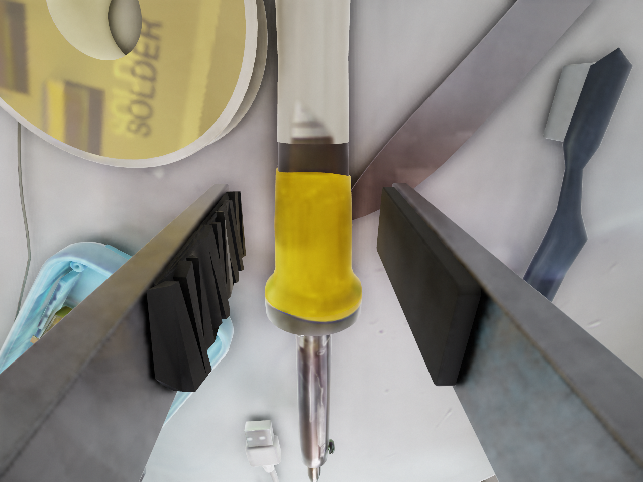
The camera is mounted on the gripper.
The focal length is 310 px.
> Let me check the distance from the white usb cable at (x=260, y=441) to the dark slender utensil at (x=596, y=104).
I'd say 0.18 meters.
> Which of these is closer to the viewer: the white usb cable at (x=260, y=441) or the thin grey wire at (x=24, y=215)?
The thin grey wire, by the look of it.
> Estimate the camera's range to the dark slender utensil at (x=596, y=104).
Close to 0.08 meters.
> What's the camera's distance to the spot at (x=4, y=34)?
It's 0.06 meters away.
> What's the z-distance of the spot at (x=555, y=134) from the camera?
The depth is 0.09 meters.
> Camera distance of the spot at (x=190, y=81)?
0.07 meters from the camera.
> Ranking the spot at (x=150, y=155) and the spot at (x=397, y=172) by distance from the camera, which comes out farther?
The farther one is the spot at (x=397, y=172).
